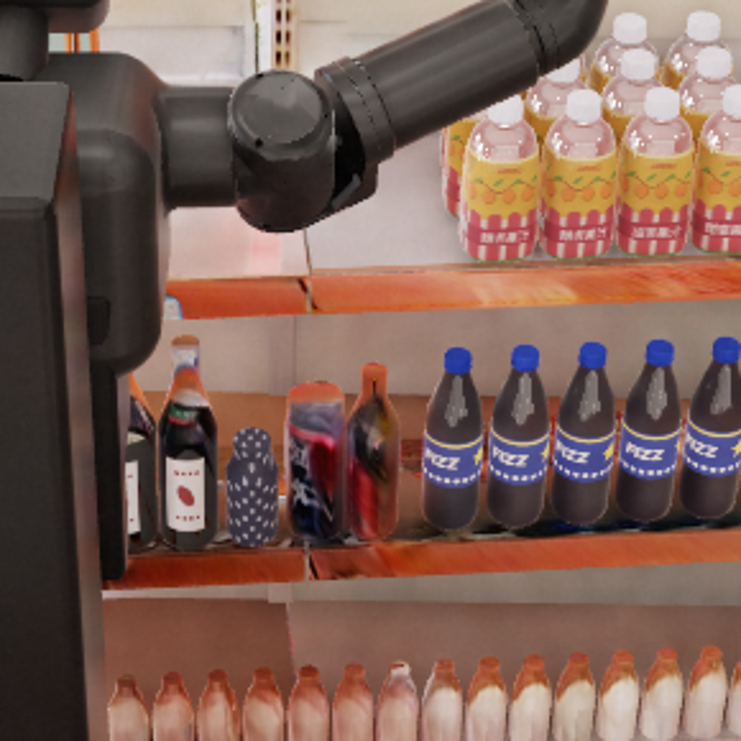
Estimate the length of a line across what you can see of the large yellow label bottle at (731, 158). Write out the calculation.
Real size ≈ 17.9 cm
Opposite edges: (722, 255), (739, 84)
Size in the image = sqrt((739 - 722)^2 + (255 - 84)^2) = 172 px
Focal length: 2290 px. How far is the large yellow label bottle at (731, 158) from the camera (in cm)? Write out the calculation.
Depth = focal length * real size / size in the image = 2290 * 17.9 / 172 = 238.3 cm
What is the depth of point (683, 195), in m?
2.286
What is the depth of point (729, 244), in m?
2.319
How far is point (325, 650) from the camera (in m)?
2.817
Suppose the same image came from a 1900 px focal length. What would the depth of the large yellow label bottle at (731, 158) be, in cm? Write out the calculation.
Depth = focal length * real size / size in the image = 1900 * 17.9 / 172 = 197.7 cm
